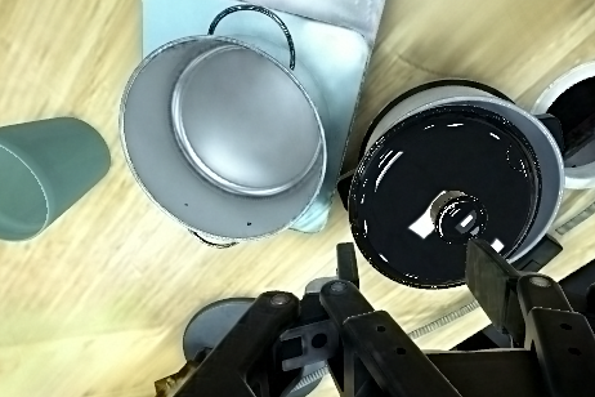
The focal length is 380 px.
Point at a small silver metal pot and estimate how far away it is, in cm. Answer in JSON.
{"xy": [231, 120], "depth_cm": 26.2}
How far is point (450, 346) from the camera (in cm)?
36.9
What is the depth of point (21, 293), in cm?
38.9
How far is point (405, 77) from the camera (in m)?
0.27
